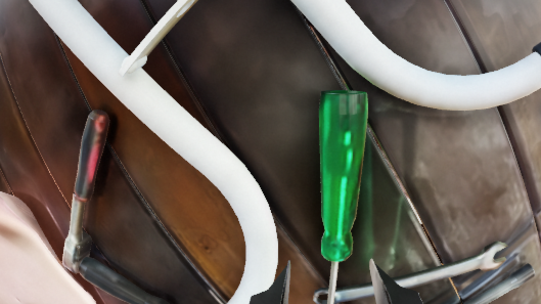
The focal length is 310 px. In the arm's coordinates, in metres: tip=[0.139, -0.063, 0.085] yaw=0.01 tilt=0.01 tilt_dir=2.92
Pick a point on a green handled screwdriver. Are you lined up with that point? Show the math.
Green handled screwdriver: at (344, 188)
Spot straight below the gripper: (327, 220)
Error right in the image ≈ 0.009 m
Error up in the image ≈ 0.022 m
Image right, in the arm's axes = (cos(yaw), sin(yaw)) = (cos(0.01), sin(0.01)) = (1.000, 0.010)
Image up, in the arm's axes = (-sin(yaw), cos(yaw)) = (-0.010, 1.000)
Move = error right × image right + error up × image up = 0.009 × (1.000, 0.010) + 0.022 × (-0.010, 1.000) = (0.009, 0.022) m
Target = tip + move = (0.139, -0.063) + (0.009, 0.022) = (0.148, -0.041) m
Length of the move = √(0.009² + 0.022²) = 0.024 m
Lined up (within 0.02 m)? 0.024 ≥ 0.02, so no
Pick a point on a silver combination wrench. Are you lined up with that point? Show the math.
Silver combination wrench: at (485, 256)
Spot straight below the gripper: (327, 220)
Error right in the image ≈ 0.118 m
Error up in the image ≈ -0.043 m
Image right, in the arm's axes = (cos(yaw), sin(yaw)) = (cos(0.01), sin(0.01)) = (1.000, 0.010)
Image up, in the arm's axes = (-sin(yaw), cos(yaw)) = (-0.010, 1.000)
Move = error right × image right + error up × image up = 0.118 × (1.000, 0.010) + (-0.043) × (-0.010, 1.000) = (0.118, -0.042) m
Target = tip + move = (0.139, -0.063) + (0.118, -0.042) = (0.257, -0.105) m
Length of the move = √(0.118² + (-0.042)²) = 0.125 m
Lined up (within 0.02 m)? 0.125 ≥ 0.02, so no
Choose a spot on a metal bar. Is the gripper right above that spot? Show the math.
Metal bar: at (484, 298)
Spot straight below the gripper: (327, 220)
Error right in the image ≈ 0.125 m
Error up in the image ≈ -0.082 m
Image right, in the arm's axes = (cos(yaw), sin(yaw)) = (cos(0.01), sin(0.01)) = (1.000, 0.010)
Image up, in the arm's axes = (-sin(yaw), cos(yaw)) = (-0.010, 1.000)
Move = error right × image right + error up × image up = 0.125 × (1.000, 0.010) + (-0.082) × (-0.010, 1.000) = (0.126, -0.081) m
Target = tip + move = (0.139, -0.063) + (0.126, -0.081) = (0.265, -0.144) m
Length of the move = √(0.126² + (-0.081)²) = 0.150 m
Lined up (within 0.02 m)? 0.150 ≥ 0.02, so no
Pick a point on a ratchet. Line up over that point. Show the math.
Ratchet: at (90, 155)
Spot straight below the gripper: (327, 220)
Error right in the image ≈ -0.154 m
Error up in the image ≈ 0.038 m
Image right, in the arm's axes = (cos(yaw), sin(yaw)) = (cos(0.01), sin(0.01)) = (1.000, 0.010)
Image up, in the arm's axes = (-sin(yaw), cos(yaw)) = (-0.010, 1.000)
Move = error right × image right + error up × image up = -0.154 × (1.000, 0.010) + 0.038 × (-0.010, 1.000) = (-0.154, 0.036) m
Target = tip + move = (0.139, -0.063) + (-0.154, 0.036) = (-0.015, -0.027) m
Length of the move = √((-0.154)² + 0.036²) = 0.158 m
Lined up before moving (within 0.02 m)? 0.158 ≥ 0.02, so no
